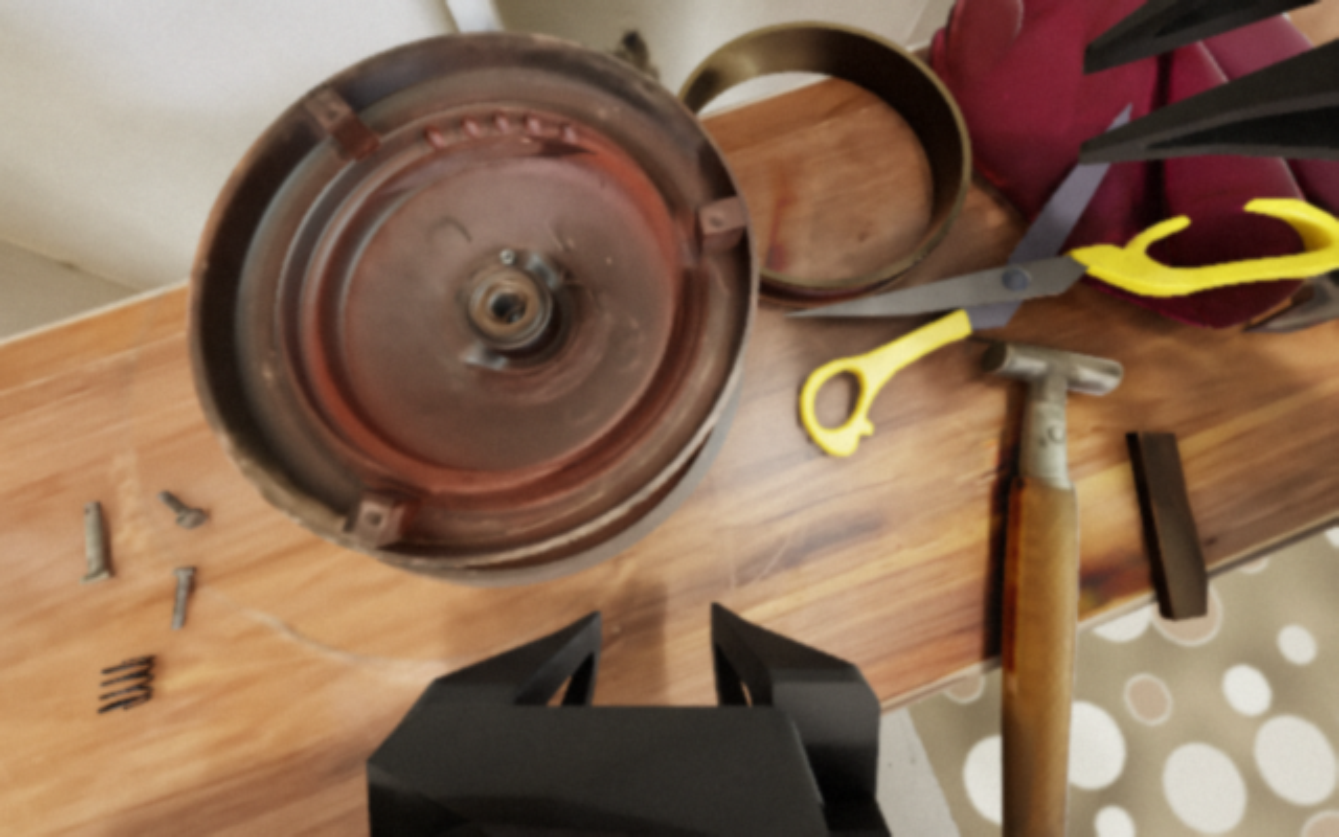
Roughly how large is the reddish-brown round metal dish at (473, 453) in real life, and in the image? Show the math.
Real size: about 23.8 cm
Edges: (186, 299), (756, 299)
Size in the image = 756 - 186 = 570 px
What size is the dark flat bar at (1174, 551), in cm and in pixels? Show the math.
Real size: about 9.8 cm
Edges: (1151, 431), (1188, 619)
Size in the image = sqrt((1188 - 1151)^2 + (619 - 431)^2) = 192 px
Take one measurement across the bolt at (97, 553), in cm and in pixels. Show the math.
Real size: about 4.6 cm
Edges: (97, 502), (97, 583)
Size in the image = 583 - 502 = 81 px
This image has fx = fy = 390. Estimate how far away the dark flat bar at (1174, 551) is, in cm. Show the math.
Distance = focal length * real size / size in the image = 390 * 9.8 / 192 = 19.9 cm
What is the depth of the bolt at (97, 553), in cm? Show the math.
Distance = focal length * real size / size in the image = 390 * 4.6 / 81 = 22.1 cm
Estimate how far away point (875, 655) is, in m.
0.21
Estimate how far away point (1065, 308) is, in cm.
23.9
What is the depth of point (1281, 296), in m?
0.20
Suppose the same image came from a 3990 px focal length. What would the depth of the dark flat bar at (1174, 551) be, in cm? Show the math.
Distance = focal length * real size / size in the image = 3990 * 9.8 / 192 = 203.7 cm
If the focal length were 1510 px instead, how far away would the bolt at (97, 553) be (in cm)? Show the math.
Distance = focal length * real size / size in the image = 1510 * 4.6 / 81 = 85.8 cm
